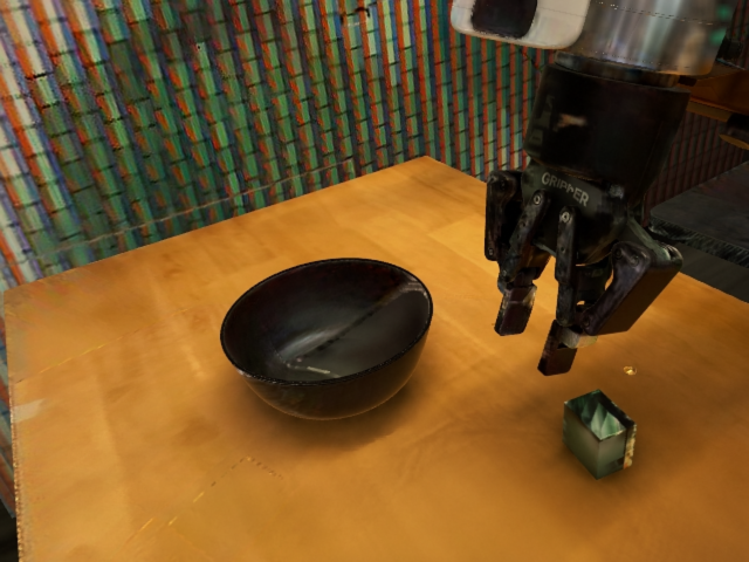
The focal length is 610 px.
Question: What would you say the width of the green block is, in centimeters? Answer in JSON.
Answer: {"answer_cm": 5.8}

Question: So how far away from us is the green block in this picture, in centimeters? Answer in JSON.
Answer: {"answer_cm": 39.3}

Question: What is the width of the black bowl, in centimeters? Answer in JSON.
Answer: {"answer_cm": 16.4}

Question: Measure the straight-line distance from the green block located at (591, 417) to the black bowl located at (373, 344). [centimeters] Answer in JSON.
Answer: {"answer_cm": 20.6}

